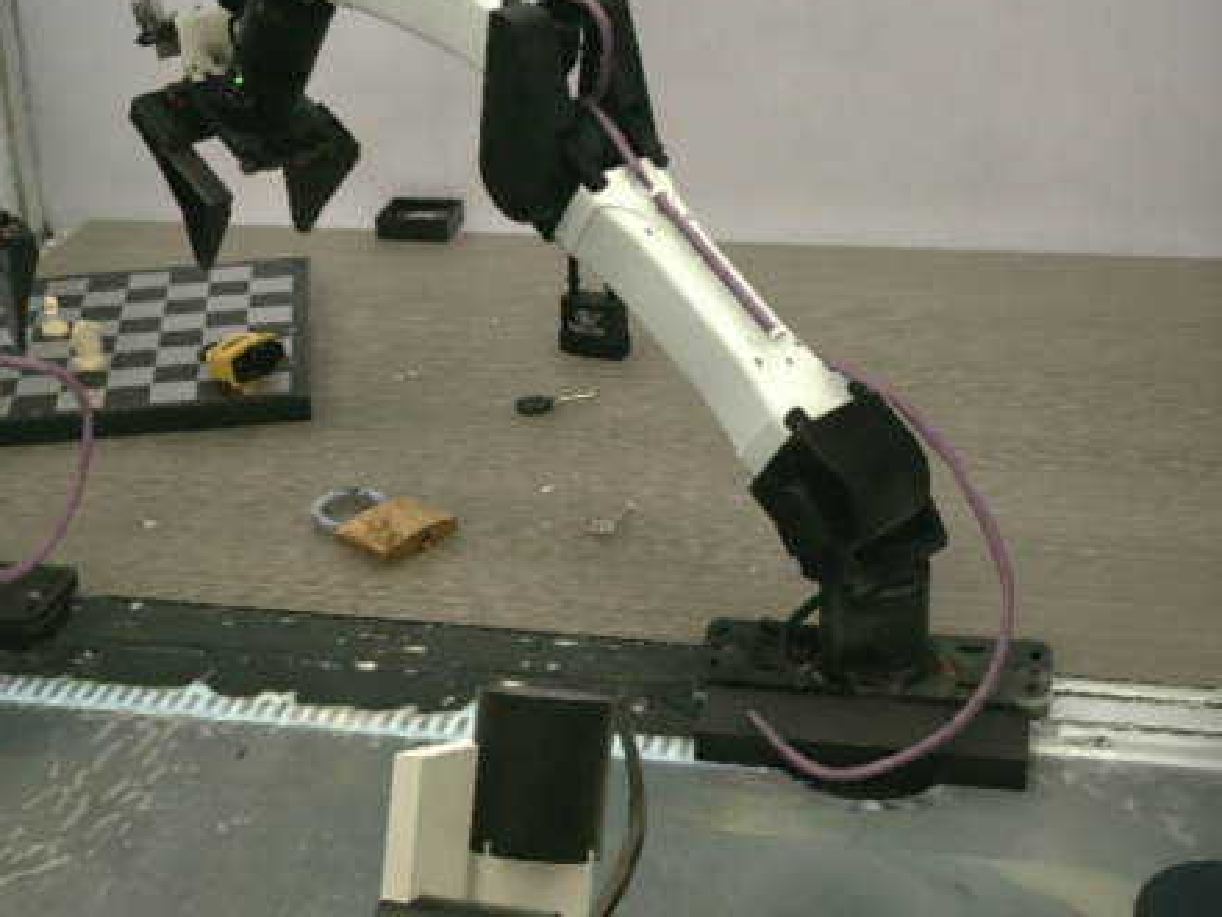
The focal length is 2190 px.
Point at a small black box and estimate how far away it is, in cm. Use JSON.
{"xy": [442, 226], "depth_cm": 200.6}
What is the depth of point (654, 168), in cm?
129.3
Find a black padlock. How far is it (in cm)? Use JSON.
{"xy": [592, 332], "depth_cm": 173.8}
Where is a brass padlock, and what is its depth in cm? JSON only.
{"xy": [376, 532], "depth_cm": 146.3}
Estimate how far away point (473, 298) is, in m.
1.88
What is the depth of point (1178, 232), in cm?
191.9
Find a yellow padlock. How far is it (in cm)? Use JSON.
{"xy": [259, 357], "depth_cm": 167.9}
